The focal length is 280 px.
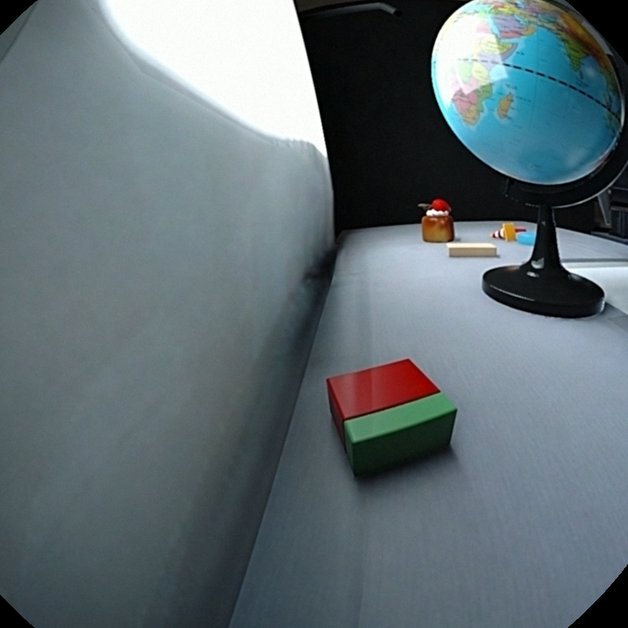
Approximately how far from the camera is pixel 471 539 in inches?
1.61

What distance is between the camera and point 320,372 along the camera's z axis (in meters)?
0.117

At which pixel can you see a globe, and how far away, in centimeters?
(497,66), 8.0 centimeters

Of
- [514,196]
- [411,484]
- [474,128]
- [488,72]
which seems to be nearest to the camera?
[411,484]

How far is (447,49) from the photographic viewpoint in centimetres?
9.8

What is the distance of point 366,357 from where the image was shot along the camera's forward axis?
123 millimetres

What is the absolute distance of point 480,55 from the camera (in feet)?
0.271

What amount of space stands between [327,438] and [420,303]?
12.2cm

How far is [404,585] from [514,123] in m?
0.184

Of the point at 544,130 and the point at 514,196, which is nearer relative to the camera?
the point at 544,130

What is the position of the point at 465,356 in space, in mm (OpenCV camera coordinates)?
(66, 18, 109)

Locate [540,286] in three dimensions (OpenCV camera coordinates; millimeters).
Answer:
(143, -17, 138)

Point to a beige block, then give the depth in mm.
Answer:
[481,251], 274 mm

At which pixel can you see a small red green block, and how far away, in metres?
[374,438], 0.061 metres

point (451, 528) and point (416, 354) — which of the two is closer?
point (451, 528)

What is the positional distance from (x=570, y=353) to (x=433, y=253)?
9.78 inches

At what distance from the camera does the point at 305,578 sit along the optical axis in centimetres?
4.0

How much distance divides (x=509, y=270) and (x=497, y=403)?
0.143 meters

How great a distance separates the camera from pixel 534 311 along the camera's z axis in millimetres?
131

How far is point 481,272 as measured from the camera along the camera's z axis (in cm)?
22.2
